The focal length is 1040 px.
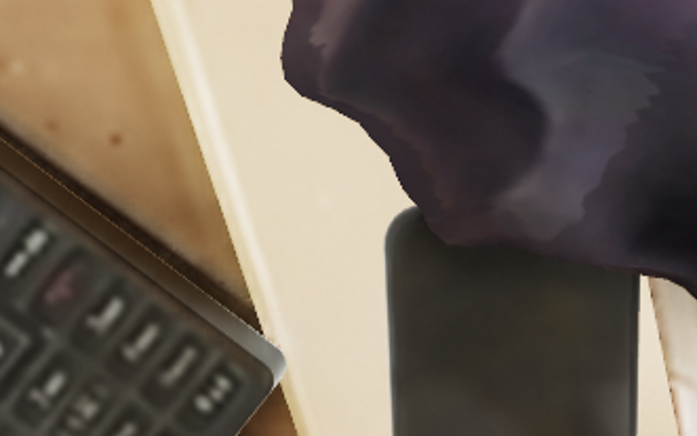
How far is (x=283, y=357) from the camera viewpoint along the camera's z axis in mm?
198

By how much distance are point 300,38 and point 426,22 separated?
0.020m

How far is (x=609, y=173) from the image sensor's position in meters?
0.151

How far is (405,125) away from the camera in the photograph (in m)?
0.163

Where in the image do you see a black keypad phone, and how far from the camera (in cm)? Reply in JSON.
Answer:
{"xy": [34, 403], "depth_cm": 19.7}

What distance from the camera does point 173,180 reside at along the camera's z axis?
0.203m

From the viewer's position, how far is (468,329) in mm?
189

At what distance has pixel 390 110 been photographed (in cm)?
16.1

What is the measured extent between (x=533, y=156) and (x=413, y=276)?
46 mm

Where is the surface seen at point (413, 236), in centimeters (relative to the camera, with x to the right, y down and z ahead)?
(1.2, 0.3, 18.6)

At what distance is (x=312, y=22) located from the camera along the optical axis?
15.1 cm

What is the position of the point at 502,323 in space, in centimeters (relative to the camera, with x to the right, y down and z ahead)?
(2.8, 1.9, 18.8)

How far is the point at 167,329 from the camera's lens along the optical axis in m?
0.190

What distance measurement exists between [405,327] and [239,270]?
1.42 inches
